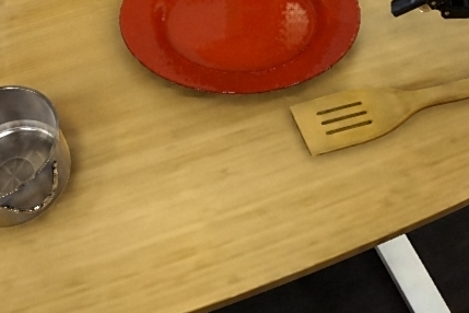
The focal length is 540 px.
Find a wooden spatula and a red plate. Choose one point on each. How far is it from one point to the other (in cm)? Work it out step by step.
Wooden spatula: pixel (380, 112), depth: about 49.4 cm
Red plate: pixel (313, 21), depth: about 58.2 cm
Gap in the image plane: about 11.6 cm
Depth gap = 58.2 - 49.4 = 8.8 cm
Straight-line distance = sqrt(gap in the image plane^2 + depth gap^2) = sqrt(11.6^2 + 8.8^2) = 14.6 cm
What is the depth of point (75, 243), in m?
0.42
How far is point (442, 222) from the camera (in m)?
1.32
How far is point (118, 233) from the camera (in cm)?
42.7
